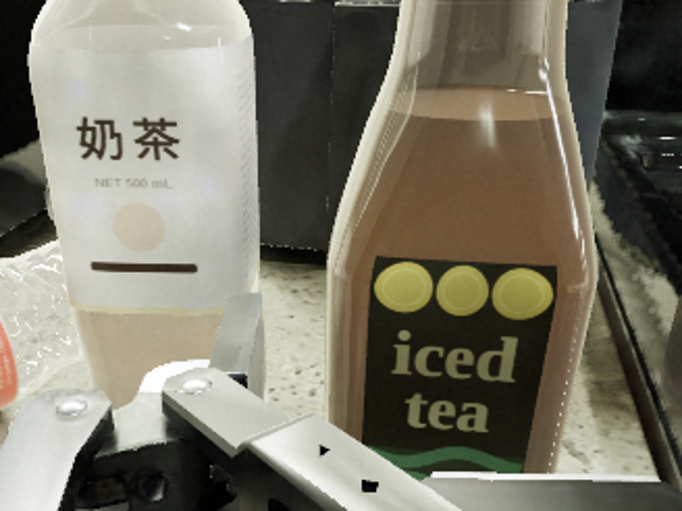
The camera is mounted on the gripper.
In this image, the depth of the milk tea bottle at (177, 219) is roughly 209 millimeters.
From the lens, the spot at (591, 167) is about 452 millimeters away.
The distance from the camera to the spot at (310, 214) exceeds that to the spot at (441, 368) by 260 millimeters.
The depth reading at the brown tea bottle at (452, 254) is 168 millimeters.
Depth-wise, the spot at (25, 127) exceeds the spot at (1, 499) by 367 millimeters.
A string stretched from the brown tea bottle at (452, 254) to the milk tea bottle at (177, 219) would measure 84 millimeters.
